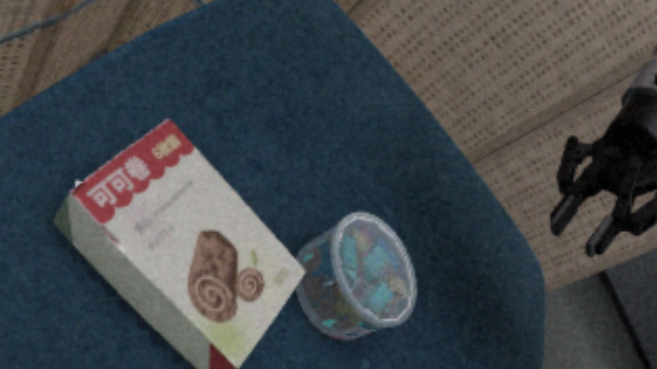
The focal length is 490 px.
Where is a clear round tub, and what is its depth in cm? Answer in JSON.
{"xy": [328, 297], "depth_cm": 38.6}
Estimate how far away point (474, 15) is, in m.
0.931
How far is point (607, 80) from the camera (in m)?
0.942
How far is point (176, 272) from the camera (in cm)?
29.2
